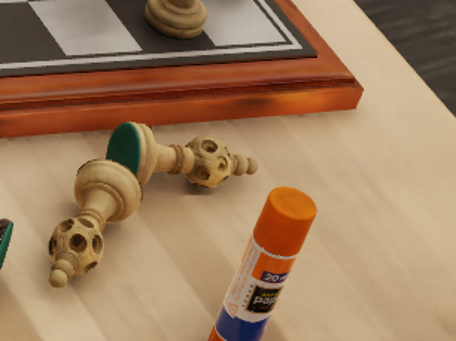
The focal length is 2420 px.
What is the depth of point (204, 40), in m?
1.104
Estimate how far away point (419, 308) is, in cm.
103.0
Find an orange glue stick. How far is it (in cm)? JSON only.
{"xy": [263, 294], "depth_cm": 93.5}
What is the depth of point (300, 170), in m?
1.083
